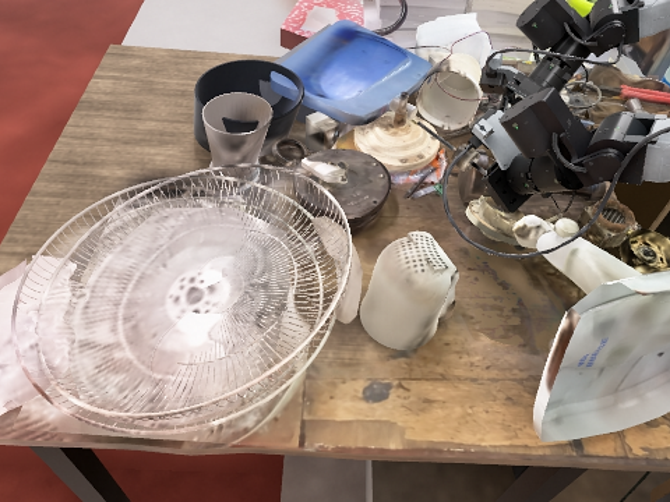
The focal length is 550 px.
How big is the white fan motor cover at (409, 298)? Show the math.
Physical size ≈ 17.8 cm
Opposite edges: (392, 348), (432, 237)
Size in pixels = √((432 − 392)² + (348 − 237)²) = 118 px
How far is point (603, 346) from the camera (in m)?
0.703
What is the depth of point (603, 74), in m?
1.261
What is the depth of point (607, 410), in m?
0.758
